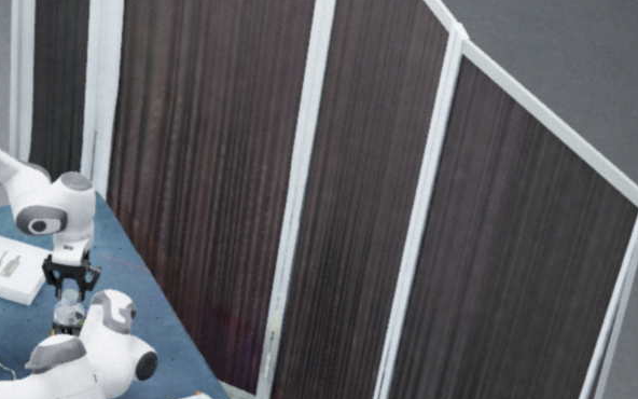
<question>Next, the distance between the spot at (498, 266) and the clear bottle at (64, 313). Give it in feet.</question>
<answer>3.4ft</answer>
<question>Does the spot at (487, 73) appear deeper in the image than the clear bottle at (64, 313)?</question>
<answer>no</answer>
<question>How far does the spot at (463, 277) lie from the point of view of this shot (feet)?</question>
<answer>11.7ft</answer>
